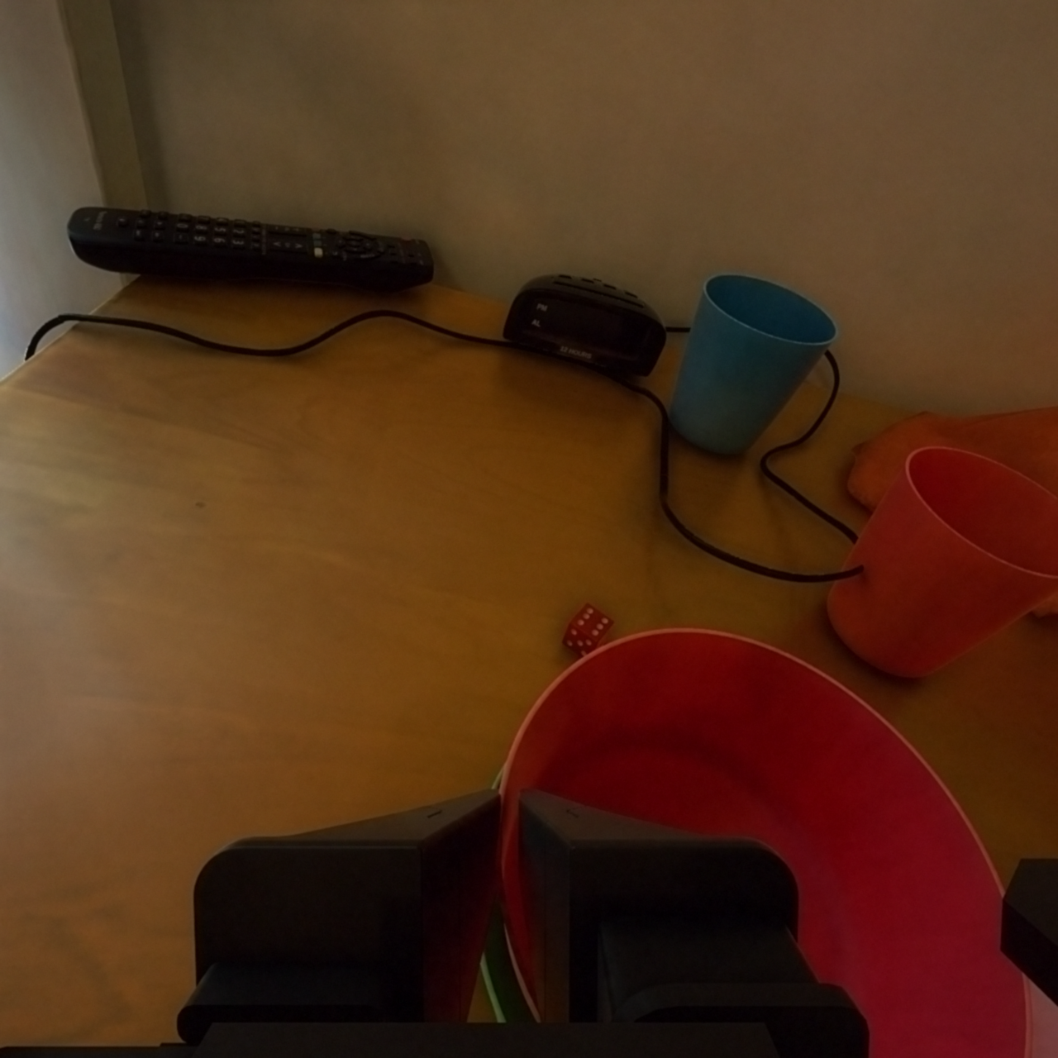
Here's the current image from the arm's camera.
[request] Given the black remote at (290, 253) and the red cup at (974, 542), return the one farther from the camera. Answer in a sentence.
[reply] That's the black remote.
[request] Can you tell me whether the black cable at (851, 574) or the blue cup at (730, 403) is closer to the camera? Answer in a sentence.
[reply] The black cable is closest.
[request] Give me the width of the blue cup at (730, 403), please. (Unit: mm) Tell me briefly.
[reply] Around 67 mm, I'd say.
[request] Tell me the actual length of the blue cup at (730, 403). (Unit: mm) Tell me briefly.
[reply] Looks like 104 mm.
